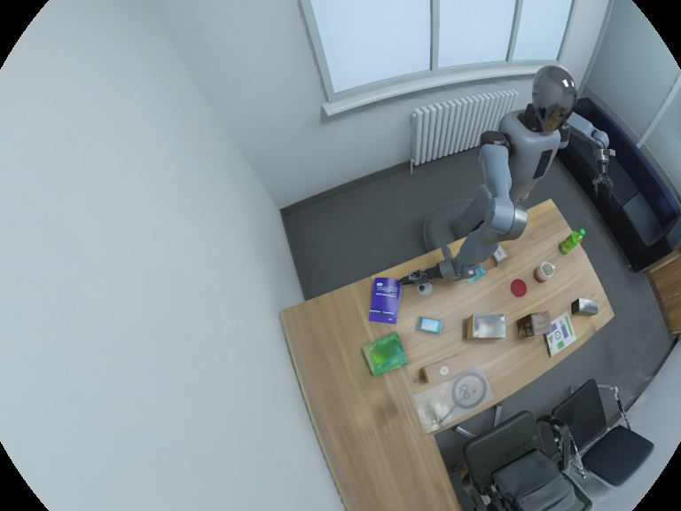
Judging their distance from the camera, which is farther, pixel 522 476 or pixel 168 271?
pixel 522 476

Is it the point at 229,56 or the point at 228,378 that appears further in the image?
the point at 229,56

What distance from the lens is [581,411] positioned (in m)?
0.965

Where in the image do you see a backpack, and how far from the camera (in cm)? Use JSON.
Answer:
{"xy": [534, 469], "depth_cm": 76.7}

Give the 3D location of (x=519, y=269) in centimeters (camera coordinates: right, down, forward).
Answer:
(83.6, 6.4, 105.7)

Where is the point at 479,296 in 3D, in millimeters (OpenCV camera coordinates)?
(606, 180, 1052)

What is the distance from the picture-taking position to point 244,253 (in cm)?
108.6

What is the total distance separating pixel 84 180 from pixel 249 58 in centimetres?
116.3

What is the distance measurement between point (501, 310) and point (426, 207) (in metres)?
1.304

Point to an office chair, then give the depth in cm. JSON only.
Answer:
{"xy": [508, 442], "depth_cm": 99.2}

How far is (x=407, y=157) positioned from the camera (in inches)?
86.34

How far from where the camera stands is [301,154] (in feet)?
5.952

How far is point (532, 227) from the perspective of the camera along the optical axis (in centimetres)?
111.9

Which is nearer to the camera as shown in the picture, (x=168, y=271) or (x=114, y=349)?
(x=114, y=349)

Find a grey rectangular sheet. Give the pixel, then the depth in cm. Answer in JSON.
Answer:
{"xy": [443, 410], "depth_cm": 89.3}

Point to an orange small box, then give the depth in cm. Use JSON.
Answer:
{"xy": [443, 370], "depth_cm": 89.9}

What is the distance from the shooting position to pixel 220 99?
1.222 m

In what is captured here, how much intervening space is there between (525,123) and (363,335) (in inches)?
41.65

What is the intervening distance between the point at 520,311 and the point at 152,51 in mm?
1871

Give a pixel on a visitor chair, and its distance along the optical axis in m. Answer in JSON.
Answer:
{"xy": [590, 423], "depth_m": 0.906}

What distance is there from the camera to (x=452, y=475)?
1.294 meters

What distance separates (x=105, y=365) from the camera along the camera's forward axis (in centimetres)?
27.3
